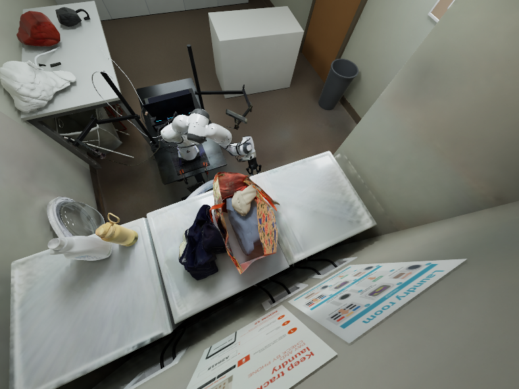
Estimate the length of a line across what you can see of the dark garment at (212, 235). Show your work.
Actual size ≈ 9.8 cm
Edges: (202, 240), (220, 232)
Apparent size = √((220 - 202)² + (240 - 232)²) = 20 px
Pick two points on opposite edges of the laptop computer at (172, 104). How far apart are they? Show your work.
Actual size ≈ 39.8 cm
Edges: (147, 111), (193, 100)
Apparent size = √((193 - 147)² + (111 - 100)²) = 47 px
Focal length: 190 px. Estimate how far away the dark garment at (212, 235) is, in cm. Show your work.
Depth = focal length · actual size / apparent size = 190 · 9.8 / 20 = 93.1 cm
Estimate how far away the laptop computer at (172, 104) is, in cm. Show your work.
Depth = focal length · actual size / apparent size = 190 · 39.8 / 47 = 160.9 cm
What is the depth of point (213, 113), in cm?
297.5
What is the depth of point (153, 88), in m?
2.06
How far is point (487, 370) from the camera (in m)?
0.24
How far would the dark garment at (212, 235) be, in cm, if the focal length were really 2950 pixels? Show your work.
Depth = focal length · actual size / apparent size = 2950 · 9.8 / 20 = 1445.5 cm
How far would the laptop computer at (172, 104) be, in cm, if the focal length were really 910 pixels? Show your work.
Depth = focal length · actual size / apparent size = 910 · 39.8 / 47 = 770.6 cm
